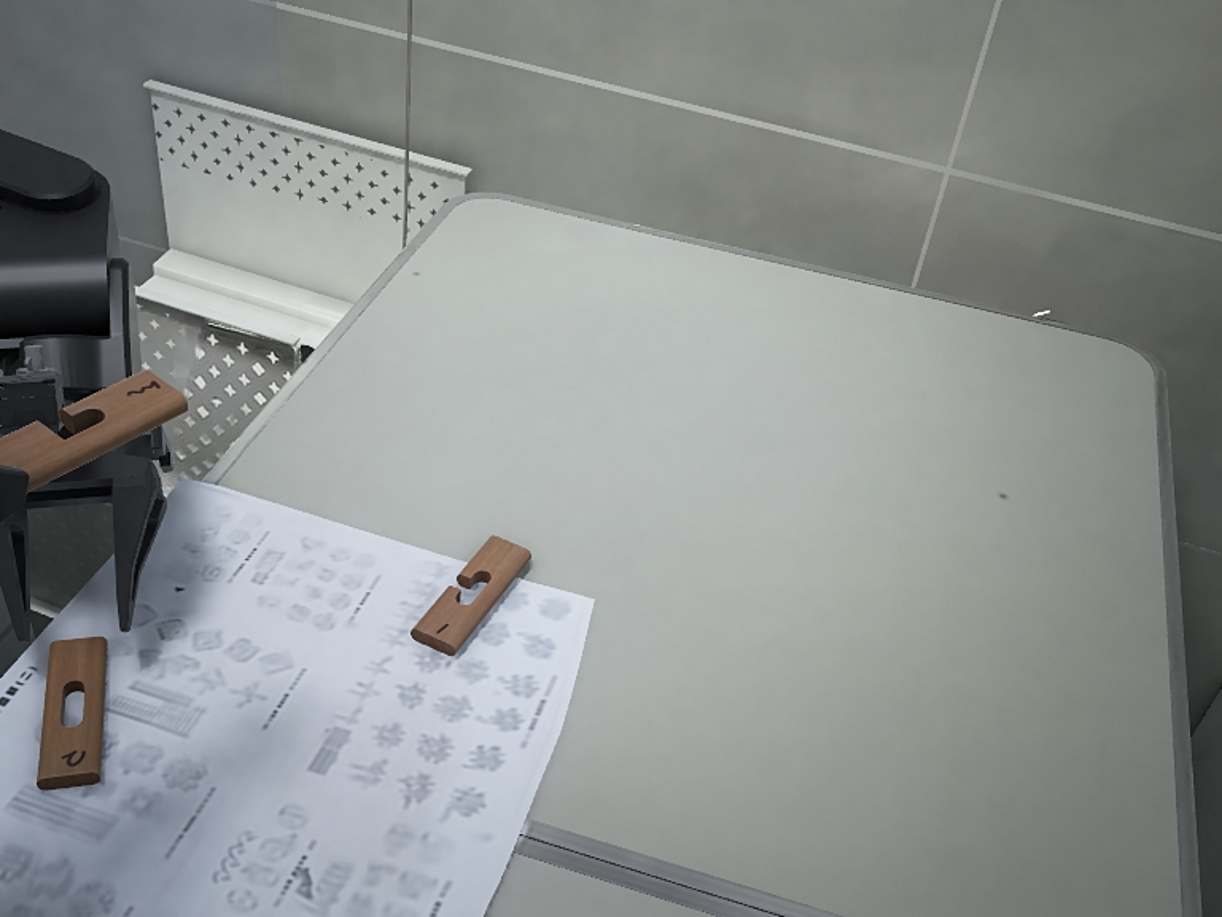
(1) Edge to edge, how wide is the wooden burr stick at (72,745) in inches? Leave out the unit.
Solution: 1.2
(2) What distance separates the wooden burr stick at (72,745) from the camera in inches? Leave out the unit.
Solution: 25.7
